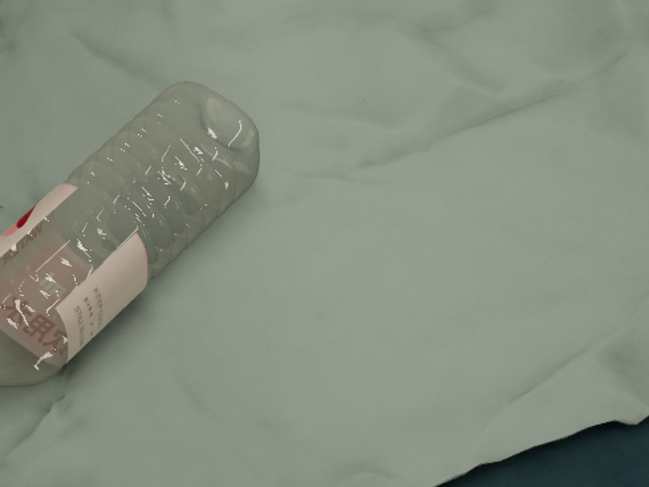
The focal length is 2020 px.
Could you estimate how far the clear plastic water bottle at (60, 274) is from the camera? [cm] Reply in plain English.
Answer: The depth of the clear plastic water bottle at (60, 274) is 97.0 centimetres.
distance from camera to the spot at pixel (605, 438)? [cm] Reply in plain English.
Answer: The spot at pixel (605, 438) sits 101.5 centimetres from the camera.
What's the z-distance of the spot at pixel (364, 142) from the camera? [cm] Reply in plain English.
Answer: The spot at pixel (364, 142) sits 111.5 centimetres from the camera.
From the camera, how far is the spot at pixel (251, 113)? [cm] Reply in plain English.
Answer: The spot at pixel (251, 113) lies at roughly 112.2 centimetres from the camera.
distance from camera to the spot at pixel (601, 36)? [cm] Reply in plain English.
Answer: The range from the camera to the spot at pixel (601, 36) is 116.7 centimetres.
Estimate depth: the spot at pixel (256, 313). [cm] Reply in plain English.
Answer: The spot at pixel (256, 313) lies at roughly 103.8 centimetres from the camera.
